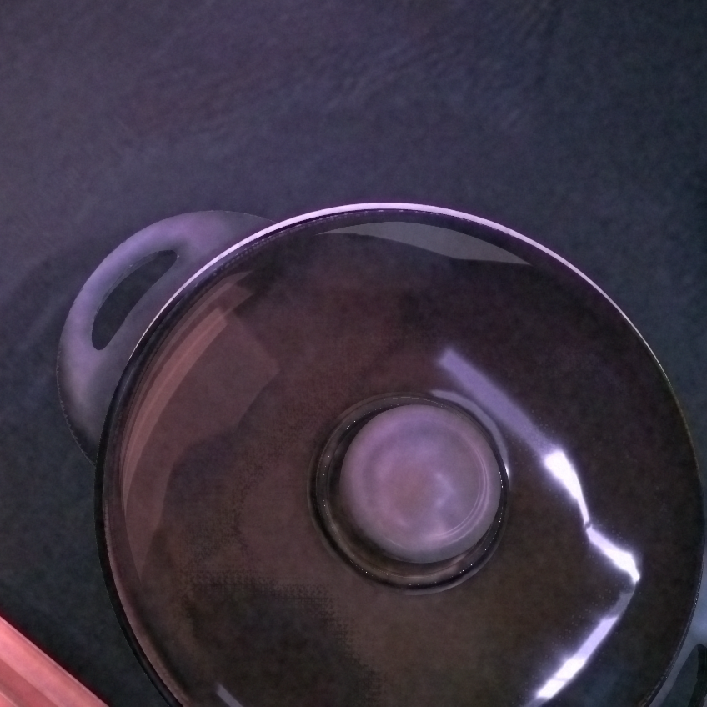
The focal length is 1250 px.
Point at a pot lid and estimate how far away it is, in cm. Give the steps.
Location: (293, 389)
Opposite edges: (96, 457), (696, 457)
Span in pixels = 696 - 96 = 600 px
Actual span ≈ 11.0 cm
Depth = focal length · actual span / span in pixels = 1250 · 11.0 / 600 = 22.9 cm
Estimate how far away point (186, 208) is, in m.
0.31
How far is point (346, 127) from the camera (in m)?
0.32
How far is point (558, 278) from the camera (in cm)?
23.9
